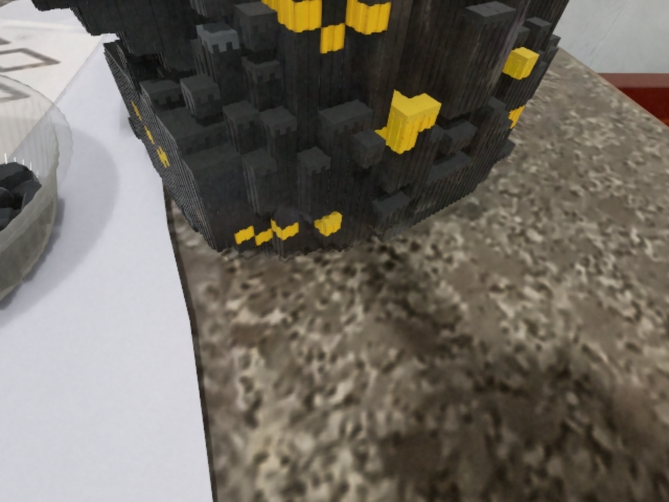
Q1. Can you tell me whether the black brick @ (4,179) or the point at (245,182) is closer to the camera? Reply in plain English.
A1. I'd say the point at (245,182).

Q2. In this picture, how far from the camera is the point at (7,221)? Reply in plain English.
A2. Depth: 13.2 centimeters.

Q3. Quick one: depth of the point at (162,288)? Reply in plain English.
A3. The camera is 13.5 centimeters from the point at (162,288).

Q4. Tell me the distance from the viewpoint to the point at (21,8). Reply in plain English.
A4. Close to 27.9 centimeters.

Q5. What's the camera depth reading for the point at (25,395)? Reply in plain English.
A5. Roughly 11.6 centimeters from the viewpoint.

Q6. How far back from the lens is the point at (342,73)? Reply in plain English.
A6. I'd say 9.4 centimeters.

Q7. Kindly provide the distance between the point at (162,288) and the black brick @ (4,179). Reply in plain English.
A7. Just about 8.1 centimeters.

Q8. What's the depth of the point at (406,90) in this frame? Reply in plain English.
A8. That's 10.6 centimeters.

